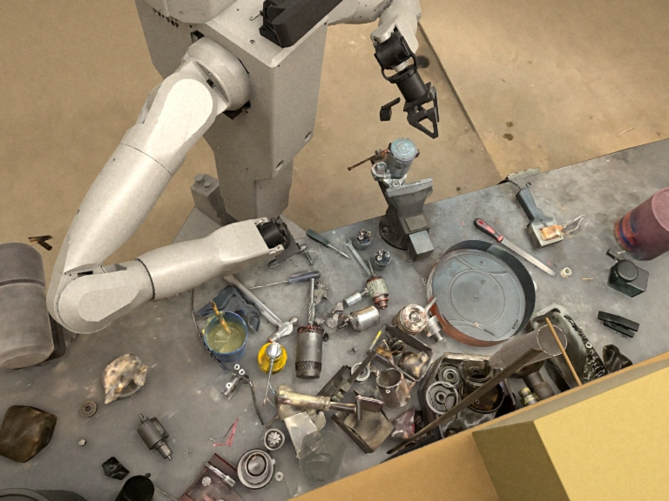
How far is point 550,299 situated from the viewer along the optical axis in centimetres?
161.3

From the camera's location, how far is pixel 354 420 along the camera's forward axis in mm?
1323

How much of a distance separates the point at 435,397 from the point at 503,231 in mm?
640

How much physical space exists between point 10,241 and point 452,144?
2360 millimetres

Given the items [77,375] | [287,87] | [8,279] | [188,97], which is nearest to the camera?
[188,97]

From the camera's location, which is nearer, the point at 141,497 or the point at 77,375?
the point at 141,497

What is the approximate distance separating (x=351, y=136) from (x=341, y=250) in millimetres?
1493

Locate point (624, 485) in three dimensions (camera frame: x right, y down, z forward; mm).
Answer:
(355, 288, 634)

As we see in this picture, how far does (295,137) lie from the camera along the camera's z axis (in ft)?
4.294

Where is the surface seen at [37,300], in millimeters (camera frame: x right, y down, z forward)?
(-745, 125, 1297)

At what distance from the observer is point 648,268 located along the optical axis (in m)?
1.699

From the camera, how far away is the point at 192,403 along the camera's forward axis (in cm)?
137.4

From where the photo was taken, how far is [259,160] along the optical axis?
1.312m

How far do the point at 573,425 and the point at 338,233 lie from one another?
104.1 cm

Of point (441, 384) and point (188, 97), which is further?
point (441, 384)

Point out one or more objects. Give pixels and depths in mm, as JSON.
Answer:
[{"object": "grey bench vise", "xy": [402, 206], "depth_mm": 1527}, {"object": "round tray", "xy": [489, 272], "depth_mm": 1620}]

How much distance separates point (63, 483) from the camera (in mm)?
1268

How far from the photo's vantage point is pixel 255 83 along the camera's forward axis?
1.054 meters
